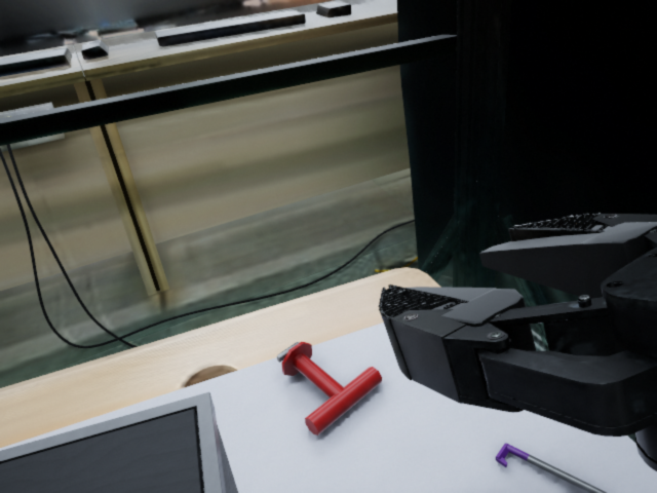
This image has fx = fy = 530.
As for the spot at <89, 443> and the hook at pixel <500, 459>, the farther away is the hook at pixel <500, 459>.
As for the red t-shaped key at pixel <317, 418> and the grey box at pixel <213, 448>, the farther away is the red t-shaped key.
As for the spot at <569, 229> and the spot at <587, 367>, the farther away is the spot at <569, 229>.
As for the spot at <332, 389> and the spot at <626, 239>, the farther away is the spot at <332, 389>.
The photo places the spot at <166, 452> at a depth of 20 cm.
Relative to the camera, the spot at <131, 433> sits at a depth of 21 cm.
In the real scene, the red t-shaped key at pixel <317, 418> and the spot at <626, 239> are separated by 25 cm, point to point.
